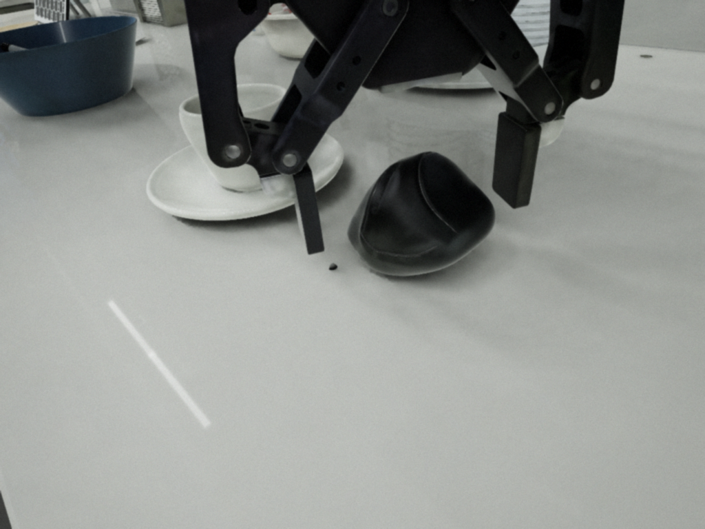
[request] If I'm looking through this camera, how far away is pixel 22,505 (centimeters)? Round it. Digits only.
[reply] 14
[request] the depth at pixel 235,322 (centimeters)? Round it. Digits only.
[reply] 20
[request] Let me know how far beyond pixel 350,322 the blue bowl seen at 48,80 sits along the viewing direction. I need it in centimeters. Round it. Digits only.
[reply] 24
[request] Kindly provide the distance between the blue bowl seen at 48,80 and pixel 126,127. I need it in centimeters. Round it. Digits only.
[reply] 10
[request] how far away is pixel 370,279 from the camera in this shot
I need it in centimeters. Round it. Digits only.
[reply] 21
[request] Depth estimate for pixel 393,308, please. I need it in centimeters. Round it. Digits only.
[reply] 20
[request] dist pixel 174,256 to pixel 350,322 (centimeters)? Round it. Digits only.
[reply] 11
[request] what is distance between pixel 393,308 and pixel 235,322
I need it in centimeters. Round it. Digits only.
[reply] 7
